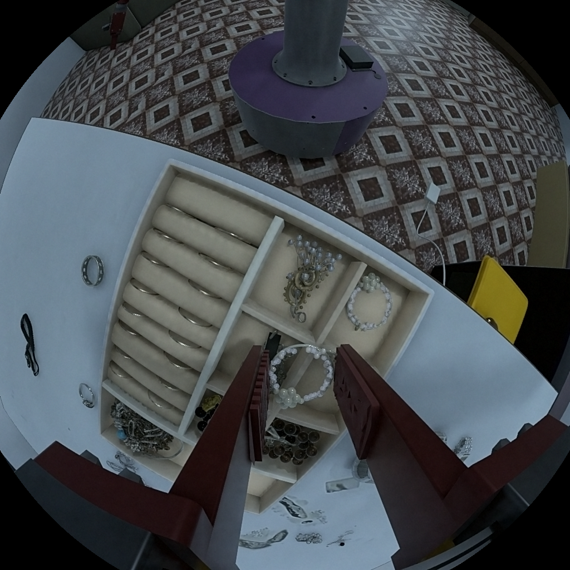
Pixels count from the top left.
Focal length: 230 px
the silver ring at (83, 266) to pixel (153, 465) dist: 6.4 inches.
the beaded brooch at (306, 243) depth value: 4.4 inches.
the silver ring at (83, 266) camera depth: 4.7 inches.
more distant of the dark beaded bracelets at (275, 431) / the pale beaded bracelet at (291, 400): The dark beaded bracelets.
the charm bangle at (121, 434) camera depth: 4.6 inches.
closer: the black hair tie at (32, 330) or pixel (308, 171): The black hair tie at (32, 330).
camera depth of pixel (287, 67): 18.9 inches.
